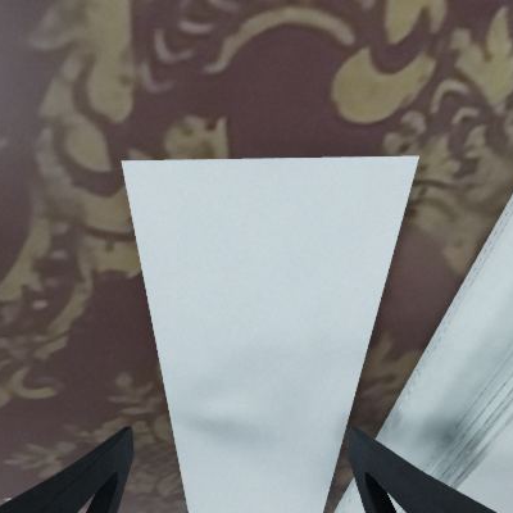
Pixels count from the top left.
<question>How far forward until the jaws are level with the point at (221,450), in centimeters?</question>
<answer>2.4 cm.</answer>
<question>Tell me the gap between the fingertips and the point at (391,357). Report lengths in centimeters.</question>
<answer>7.5 cm.</answer>
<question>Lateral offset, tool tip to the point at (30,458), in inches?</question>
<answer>Left by 4.3 in.</answer>
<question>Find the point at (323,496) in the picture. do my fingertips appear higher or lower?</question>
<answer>Higher.</answer>
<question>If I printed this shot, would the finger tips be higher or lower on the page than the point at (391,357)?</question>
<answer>Lower.</answer>
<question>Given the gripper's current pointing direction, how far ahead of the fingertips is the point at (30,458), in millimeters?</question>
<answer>23 mm.</answer>
